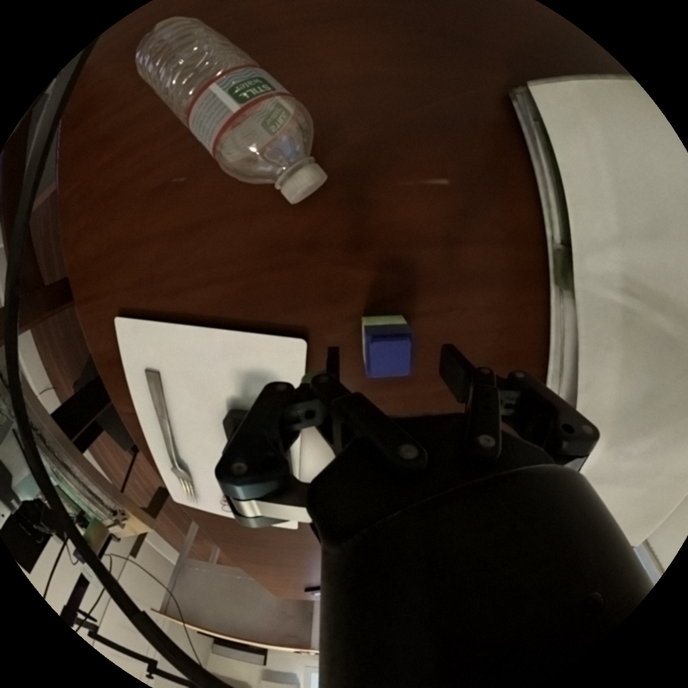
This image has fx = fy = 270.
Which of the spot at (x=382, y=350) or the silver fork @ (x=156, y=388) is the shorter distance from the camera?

The spot at (x=382, y=350).

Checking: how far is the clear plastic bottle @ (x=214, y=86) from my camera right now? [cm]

8.8 centimeters.

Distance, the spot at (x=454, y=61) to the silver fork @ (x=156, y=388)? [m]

0.408 meters.

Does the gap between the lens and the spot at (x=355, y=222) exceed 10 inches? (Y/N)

N.

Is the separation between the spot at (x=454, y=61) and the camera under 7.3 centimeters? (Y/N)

N.

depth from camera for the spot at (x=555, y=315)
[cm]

19.8 centimeters.

